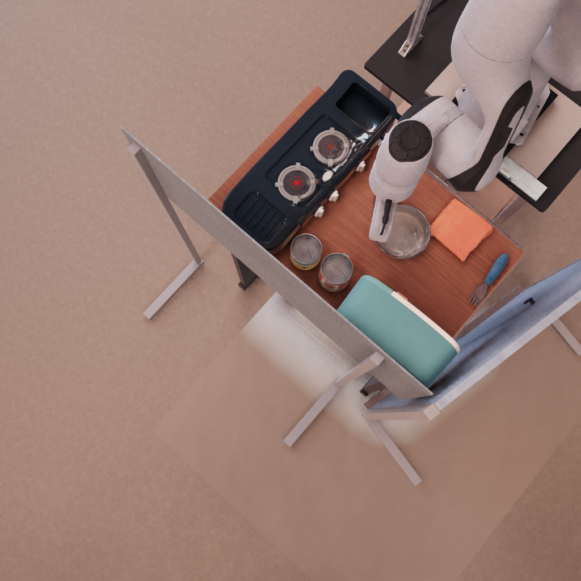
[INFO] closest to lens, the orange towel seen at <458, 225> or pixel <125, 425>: orange towel seen at <458, 225>
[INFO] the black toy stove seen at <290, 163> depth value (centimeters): 134
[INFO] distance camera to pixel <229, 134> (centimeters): 217
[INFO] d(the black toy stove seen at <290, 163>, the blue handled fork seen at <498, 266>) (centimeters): 50
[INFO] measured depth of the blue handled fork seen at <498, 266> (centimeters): 132
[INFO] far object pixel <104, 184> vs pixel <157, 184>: pixel <104, 184>
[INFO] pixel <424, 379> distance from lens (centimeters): 114
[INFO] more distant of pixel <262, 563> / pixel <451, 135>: pixel <262, 563>
